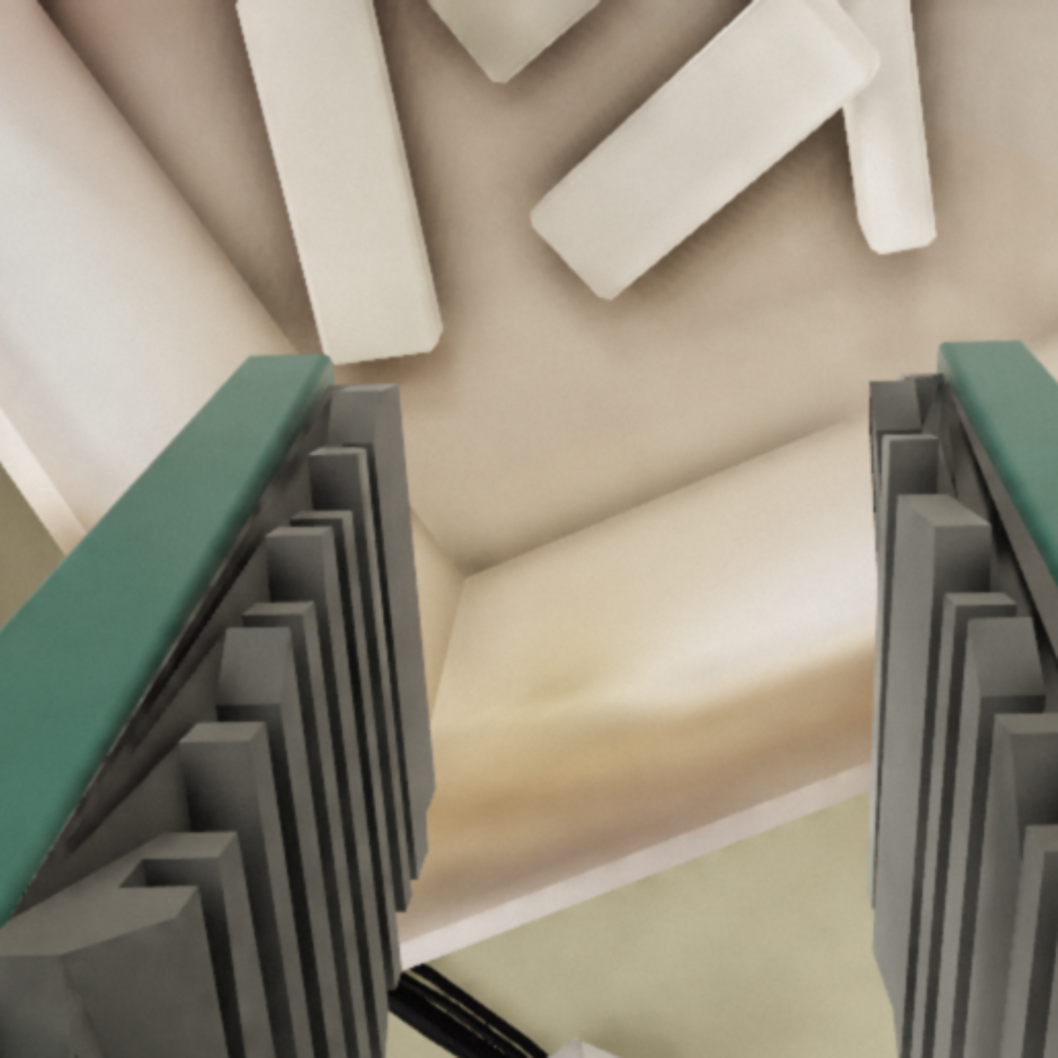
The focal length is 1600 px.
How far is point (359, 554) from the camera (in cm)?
6.6
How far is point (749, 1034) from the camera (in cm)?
19.3
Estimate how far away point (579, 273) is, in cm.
14.2
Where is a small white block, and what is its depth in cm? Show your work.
Pixel: (374, 304)
Opposite edges: (283, 187), (405, 160)
Size in the image = √((405 - 283)² + (187 - 160)²) = 125 px
Physical size ≈ 1.1 cm
Depth = focal length · physical size / size in the image = 1600 · 1.1 / 125 = 14.1 cm
